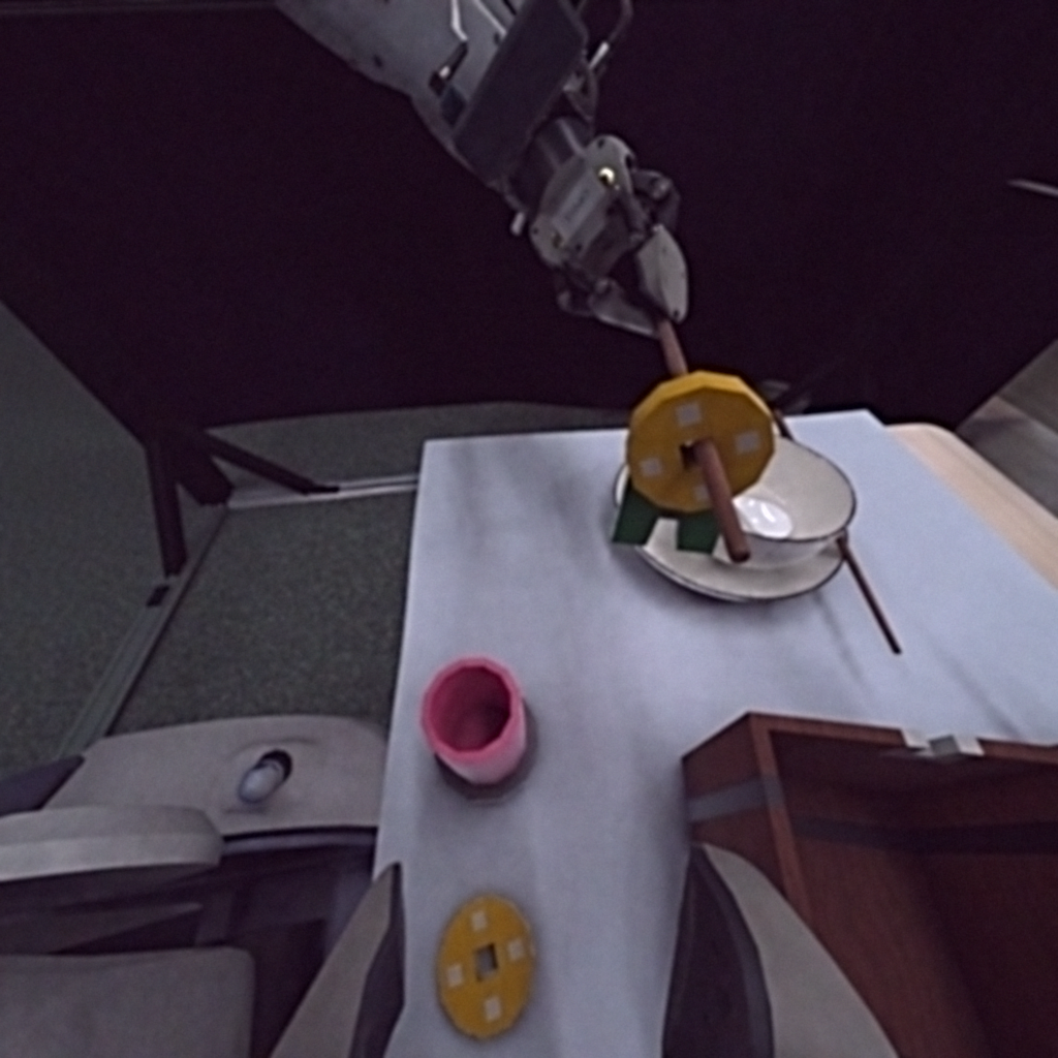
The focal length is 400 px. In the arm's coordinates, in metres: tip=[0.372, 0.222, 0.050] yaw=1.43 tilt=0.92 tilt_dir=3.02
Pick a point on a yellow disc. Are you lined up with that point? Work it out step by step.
Yellow disc: pixel (503, 987)
Going straight down, the gripper lands at: (538, 859)
Gap right in the picture ≈ -0.016 m
Gap up in the picture ≈ -0.043 m
Picture right, in the arm's axes = (cos(yaw), sin(yaw)) = (cos(1.43), sin(1.43)) = (0.140, 0.990)
Picture up, in the arm's axes = (-sin(yaw), cos(yaw)) = (-0.990, 0.140)
Move = gap right × picture right + gap up × picture up = -0.016 × (0.140, 0.990) + (-0.043) × (-0.990, 0.140) = (0.040, -0.022) m
Target = tip + move = (0.372, 0.222) + (0.040, -0.022) = (0.412, 0.200) m
Length of the move = √(0.040² + (-0.022)²) = 0.046 m
Lined up (within 0.02 m)? 0.046 ≥ 0.02, so no
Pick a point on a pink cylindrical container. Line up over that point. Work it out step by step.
Pink cylindrical container: pixel (475, 696)
Going straight down, the gripper lands at: (538, 859)
Gap right in the picture ≈ -0.036 m
Gap up in the picture ≈ 0.076 m
Picture right, in the arm's axes = (cos(yaw), sin(yaw)) = (cos(1.43), sin(1.43)) = (0.140, 0.990)
Picture up, in the arm's axes = (-sin(yaw), cos(yaw)) = (-0.990, 0.140)
Move = gap right × picture right + gap up × picture up = -0.036 × (0.140, 0.990) + 0.076 × (-0.990, 0.140) = (-0.080, -0.025) m
Target = tip + move = (0.372, 0.222) + (-0.080, -0.025) = (0.292, 0.197) m
Length of the move = √((-0.080)² + (-0.025)²) = 0.084 m
Lined up to begin with (within 0.02 m)? 0.084 ≥ 0.02, so no
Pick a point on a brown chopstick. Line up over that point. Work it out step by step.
Brown chopstick: pixel (722, 507)
Going straight down, the gripper lands at: (538, 859)
Gap right in the picture ≈ 0.045 m
Gap up in the picture ≈ 0.064 m
Picture right, in the arm's axes = (cos(yaw), sin(yaw)) = (cos(1.43), sin(1.43)) = (0.140, 0.990)
Picture up, in the arm's axes = (-sin(yaw), cos(yaw)) = (-0.990, 0.140)
Move = gap right × picture right + gap up × picture up = 0.045 × (0.140, 0.990) + 0.064 × (-0.990, 0.140) = (-0.057, 0.054) m
Target = tip + move = (0.372, 0.222) + (-0.057, 0.054) = (0.315, 0.276) m
Length of the move = √((-0.057)² + 0.054²) = 0.079 m
Lined up to begin with (within 0.02 m)? 0.079 ≥ 0.02, so no
